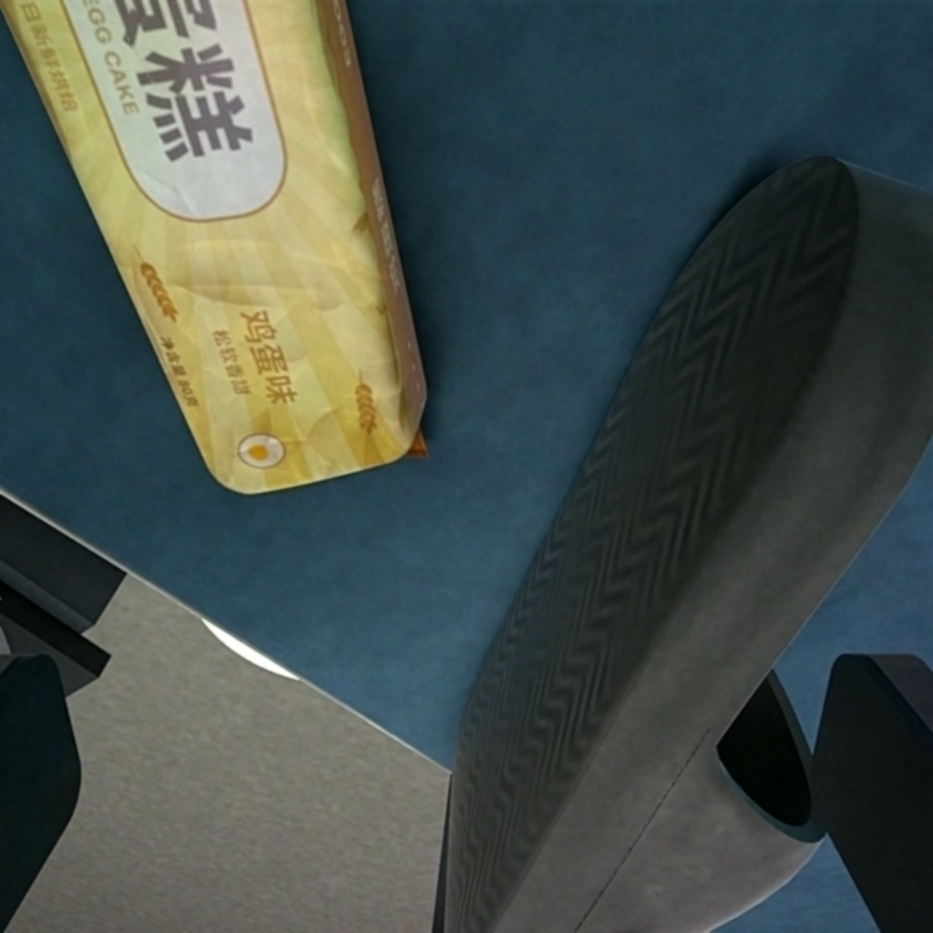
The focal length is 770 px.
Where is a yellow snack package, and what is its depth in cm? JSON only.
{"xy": [290, 367], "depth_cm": 17.9}
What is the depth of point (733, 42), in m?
0.162
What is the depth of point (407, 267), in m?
0.198
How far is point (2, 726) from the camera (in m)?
0.074
